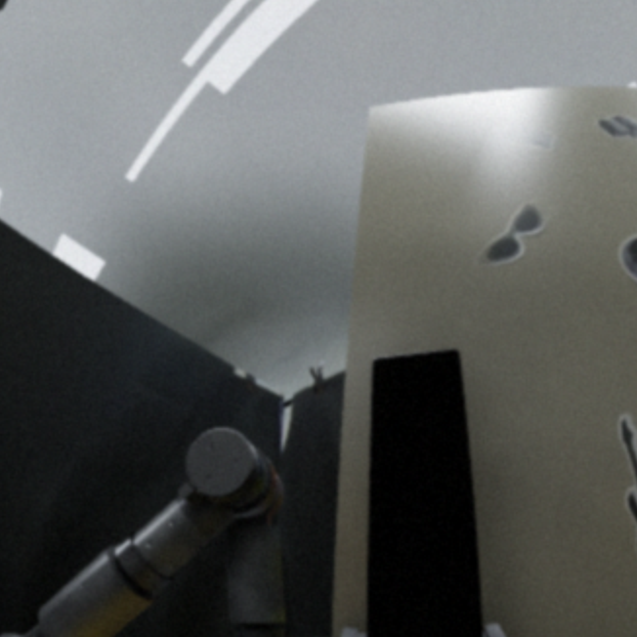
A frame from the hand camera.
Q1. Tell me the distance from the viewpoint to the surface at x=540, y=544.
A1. 12.4cm

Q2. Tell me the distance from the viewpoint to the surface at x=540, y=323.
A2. 18.2cm

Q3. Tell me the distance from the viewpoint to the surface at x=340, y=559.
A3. 14.4cm

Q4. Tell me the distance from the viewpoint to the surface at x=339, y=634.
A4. 12.6cm

